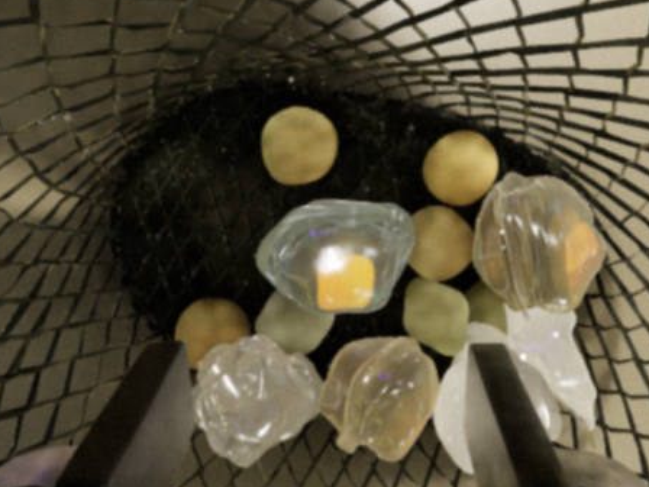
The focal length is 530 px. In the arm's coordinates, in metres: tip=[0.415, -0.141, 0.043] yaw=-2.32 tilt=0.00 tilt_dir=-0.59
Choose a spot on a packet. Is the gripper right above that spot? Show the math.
Packet: at (335, 252)
Spot straight below the gripper: (335, 285)
Error right in the picture ≈ 0.000 m
Error up in the picture ≈ 0.009 m
Picture right, in the arm's axes = (cos(yaw), sin(yaw)) = (cos(-2.32), sin(-2.32)) = (-0.681, -0.732)
Picture up, in the arm's axes = (-sin(yaw), cos(yaw)) = (0.732, -0.681)
Move = error right · picture right + error up · picture up = 0.000 · (-0.681, -0.732) + 0.009 · (0.732, -0.681) = (0.007, -0.006) m
Goal = tip + move = (0.415, -0.141) + (0.007, -0.006) = (0.422, -0.147) m
Length of the move = √(0.007² + (-0.006)²) = 0.009 m
Lined up (within 0.02 m)? 0.009 < 0.02, so yes
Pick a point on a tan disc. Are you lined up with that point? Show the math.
Tan disc: at (438, 229)
Spot straight below the gripper: (335, 285)
Error right in the picture ≈ 0.032 m
Error up in the picture ≈ 0.010 m
Picture right, in the arm's axes = (cos(yaw), sin(yaw)) = (cos(-2.32), sin(-2.32)) = (-0.681, -0.732)
Picture up, in the arm's axes = (-sin(yaw), cos(yaw)) = (0.732, -0.681)
Move = error right · picture right + error up · picture up = 0.032 · (-0.681, -0.732) + 0.010 · (0.732, -0.681) = (-0.014, -0.030) m
Goal = tip + move = (0.415, -0.141) + (-0.014, -0.030) = (0.401, -0.171) m
Length of the move = √((-0.014)² + (-0.030)²) = 0.033 m
Lined up (within 0.02 m)? 0.033 ≥ 0.02, so no
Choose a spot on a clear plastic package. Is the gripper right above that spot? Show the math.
Clear plastic package: at (404, 381)
Spot straight below the gripper: (335, 285)
Error right in the picture ≈ 0.021 m
Error up in the picture ≈ -0.030 m
Picture right, in the arm's axes = (cos(yaw), sin(yaw)) = (cos(-2.32), sin(-2.32)) = (-0.681, -0.732)
Picture up, in the arm's axes = (-sin(yaw), cos(yaw)) = (0.732, -0.681)
Move = error right · picture right + error up · picture up = 0.021 · (-0.681, -0.732) + (-0.030) · (0.732, -0.681) = (-0.036, 0.005) m
Goal = tip + move = (0.415, -0.141) + (-0.036, 0.005) = (0.379, -0.136) m
Length of the move = √((-0.036)² + 0.005²) = 0.036 m
Lined up (within 0.02 m)? 0.036 ≥ 0.02, so no
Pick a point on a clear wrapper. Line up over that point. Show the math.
Clear wrapper: at (257, 376)
Spot straight below the gripper: (335, 285)
Error right in the picture ≈ -0.025 m
Error up in the picture ≈ -0.034 m
Picture right, in the arm's axes = (cos(yaw), sin(yaw)) = (cos(-2.32), sin(-2.32)) = (-0.681, -0.732)
Picture up, in the arm's axes = (-sin(yaw), cos(yaw)) = (0.732, -0.681)
Move = error right · picture right + error up · picture up = -0.025 · (-0.681, -0.732) + (-0.034) · (0.732, -0.681) = (-0.008, 0.041) m
Goal = tip + move = (0.415, -0.141) + (-0.008, 0.041) = (0.407, -0.100) m
Length of the move = √((-0.008)² + 0.041²) = 0.042 m
Lined up before moving (within 0.02 m)? 0.042 ≥ 0.02, so no
